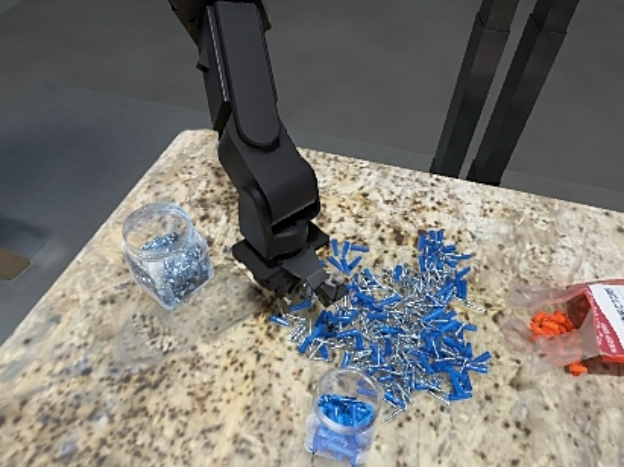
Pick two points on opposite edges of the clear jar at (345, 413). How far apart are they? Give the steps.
Actual size ≈ 6.5 cm
Endpoints: (311, 404), (377, 423)
Size in pixels = √((377 − 311)² + (423 − 404)²) = 69 px
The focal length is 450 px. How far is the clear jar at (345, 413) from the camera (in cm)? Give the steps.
Distance = focal length × actual size / size in pixels = 450 × 6.5 / 69 = 42.4 cm
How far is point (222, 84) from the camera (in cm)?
43.6
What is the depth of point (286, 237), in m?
0.477
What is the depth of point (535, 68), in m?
0.830
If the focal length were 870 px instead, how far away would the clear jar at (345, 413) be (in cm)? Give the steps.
Distance = focal length × actual size / size in pixels = 870 × 6.5 / 69 = 82.0 cm
